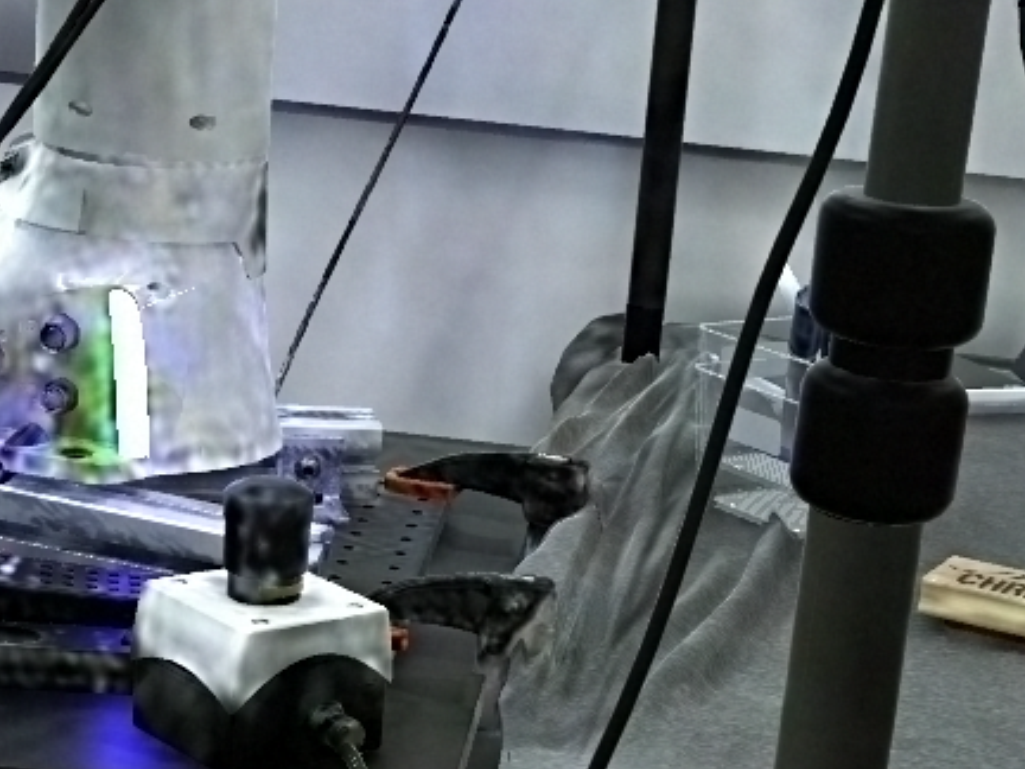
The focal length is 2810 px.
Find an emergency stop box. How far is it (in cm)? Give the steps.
Location: (257, 623)
Edges: (133, 627), (389, 627)
Size in pixels = 389 - 133 = 256 px
Actual size ~ 10.4 cm
Distance from the camera = focal length * actual size / size in pixels = 2810 * 10.4 / 256 = 114.2 cm
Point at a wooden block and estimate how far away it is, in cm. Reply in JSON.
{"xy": [952, 594], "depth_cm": 138.2}
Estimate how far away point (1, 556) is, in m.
1.25
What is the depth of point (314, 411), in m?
1.46
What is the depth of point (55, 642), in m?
1.19
